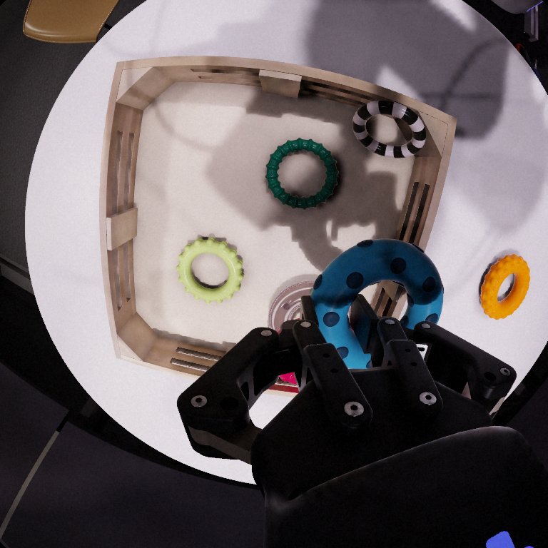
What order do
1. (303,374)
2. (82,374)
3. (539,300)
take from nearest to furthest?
1. (303,374)
2. (539,300)
3. (82,374)

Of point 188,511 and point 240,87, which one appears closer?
point 240,87

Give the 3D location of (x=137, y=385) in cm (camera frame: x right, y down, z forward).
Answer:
(-21.0, 17.1, 34.3)

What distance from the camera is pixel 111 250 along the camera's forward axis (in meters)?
0.21

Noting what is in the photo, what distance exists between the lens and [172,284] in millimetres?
266

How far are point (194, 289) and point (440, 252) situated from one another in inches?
10.27

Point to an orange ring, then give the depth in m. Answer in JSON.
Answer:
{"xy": [508, 264], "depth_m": 0.222}

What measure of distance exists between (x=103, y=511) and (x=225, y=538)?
1.675ft

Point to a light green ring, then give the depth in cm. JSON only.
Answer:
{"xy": [190, 252], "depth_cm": 23.8}

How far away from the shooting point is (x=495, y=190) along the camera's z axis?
0.695 ft

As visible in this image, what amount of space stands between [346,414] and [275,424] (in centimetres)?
2.1

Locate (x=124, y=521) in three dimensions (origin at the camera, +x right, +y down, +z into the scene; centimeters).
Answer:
(-59.2, 98.2, 59.0)

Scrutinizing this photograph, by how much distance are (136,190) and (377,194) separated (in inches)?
9.07

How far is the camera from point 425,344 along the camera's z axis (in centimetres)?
11.1

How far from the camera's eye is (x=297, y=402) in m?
0.08

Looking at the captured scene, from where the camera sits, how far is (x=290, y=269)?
0.836 feet

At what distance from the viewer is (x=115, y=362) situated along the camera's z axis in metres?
0.33

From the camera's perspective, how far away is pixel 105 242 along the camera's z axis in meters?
0.20

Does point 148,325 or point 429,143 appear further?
point 148,325

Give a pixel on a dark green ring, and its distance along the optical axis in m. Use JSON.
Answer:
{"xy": [317, 197], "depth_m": 0.217}
